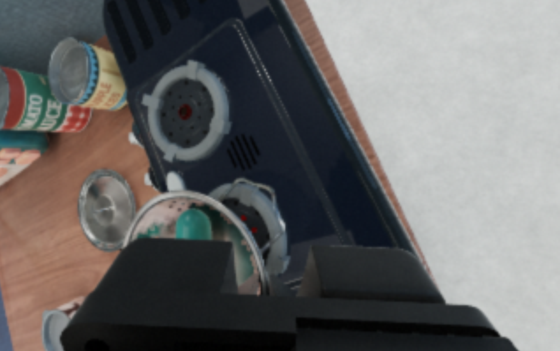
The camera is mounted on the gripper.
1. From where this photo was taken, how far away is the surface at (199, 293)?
4 cm
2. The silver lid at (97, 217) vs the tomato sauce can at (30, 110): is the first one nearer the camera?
no
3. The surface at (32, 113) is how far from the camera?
26 cm
